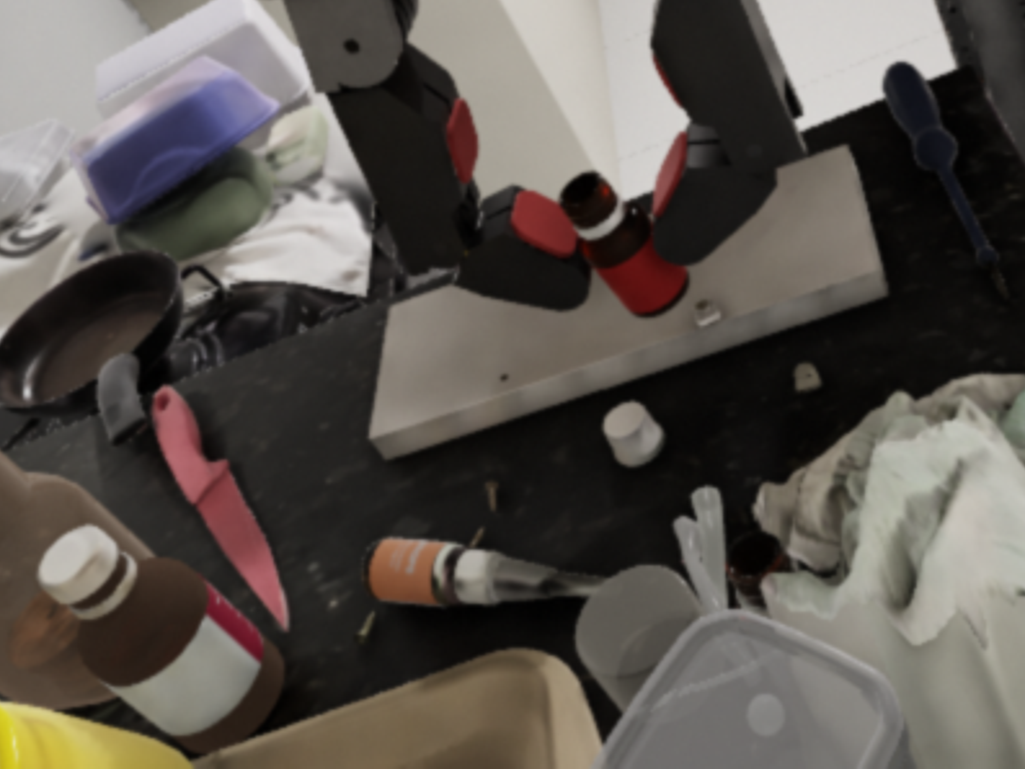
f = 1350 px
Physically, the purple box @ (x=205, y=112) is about 5.8 inches in length.
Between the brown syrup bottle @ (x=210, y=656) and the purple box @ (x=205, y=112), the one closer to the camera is the brown syrup bottle.
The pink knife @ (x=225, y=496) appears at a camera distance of 27.4 inches.
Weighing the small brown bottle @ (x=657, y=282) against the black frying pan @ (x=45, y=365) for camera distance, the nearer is the small brown bottle.
